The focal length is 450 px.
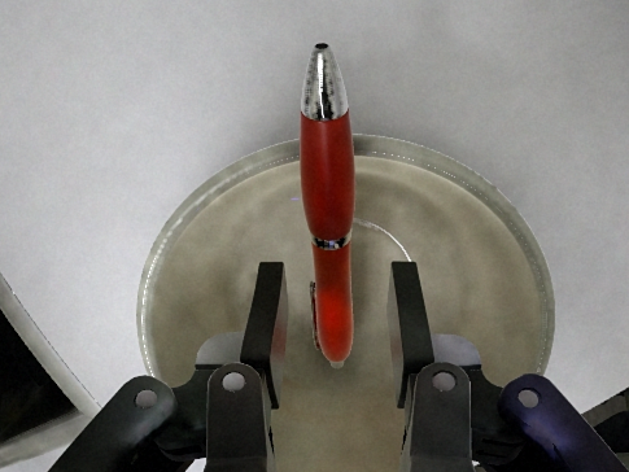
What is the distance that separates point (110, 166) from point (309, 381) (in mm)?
125

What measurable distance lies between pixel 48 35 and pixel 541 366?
0.231 metres

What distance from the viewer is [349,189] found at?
10.5cm

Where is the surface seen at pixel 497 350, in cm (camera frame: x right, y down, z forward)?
(6.5, 4.1, 15.0)

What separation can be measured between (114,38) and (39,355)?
17.2 centimetres

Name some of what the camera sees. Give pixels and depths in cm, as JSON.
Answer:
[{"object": "red pen", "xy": [331, 154], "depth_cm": 9.6}]

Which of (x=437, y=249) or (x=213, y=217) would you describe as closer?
(x=213, y=217)

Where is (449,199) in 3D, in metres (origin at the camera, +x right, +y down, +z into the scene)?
(0.043, -0.012, 0.139)

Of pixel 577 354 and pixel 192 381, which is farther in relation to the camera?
pixel 577 354

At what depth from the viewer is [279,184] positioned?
0.150 meters

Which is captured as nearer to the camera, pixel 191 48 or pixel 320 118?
pixel 320 118

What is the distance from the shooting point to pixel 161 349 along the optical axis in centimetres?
13.9

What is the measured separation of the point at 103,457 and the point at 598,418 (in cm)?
163.9

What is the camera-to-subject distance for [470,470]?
0.228 ft

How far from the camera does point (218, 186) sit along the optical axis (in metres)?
0.115

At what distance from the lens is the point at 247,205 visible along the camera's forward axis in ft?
0.496

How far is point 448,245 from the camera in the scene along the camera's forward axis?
0.165m

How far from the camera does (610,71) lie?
15.3 centimetres
